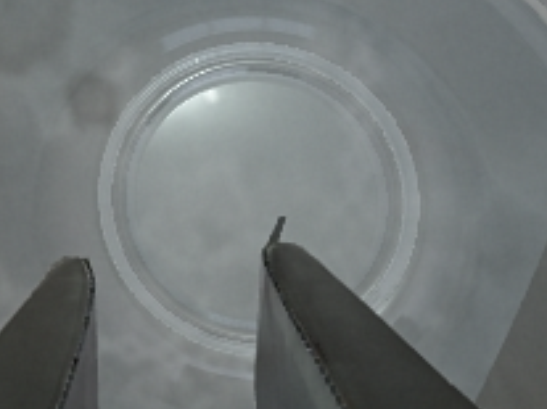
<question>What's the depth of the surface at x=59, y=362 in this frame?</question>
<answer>Depth: 5.3 centimeters.</answer>
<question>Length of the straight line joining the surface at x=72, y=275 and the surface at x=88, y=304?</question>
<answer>The distance is about 0.6 centimeters.</answer>
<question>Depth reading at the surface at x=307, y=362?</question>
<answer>5.7 centimeters.</answer>
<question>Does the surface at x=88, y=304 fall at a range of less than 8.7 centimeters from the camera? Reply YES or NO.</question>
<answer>YES</answer>
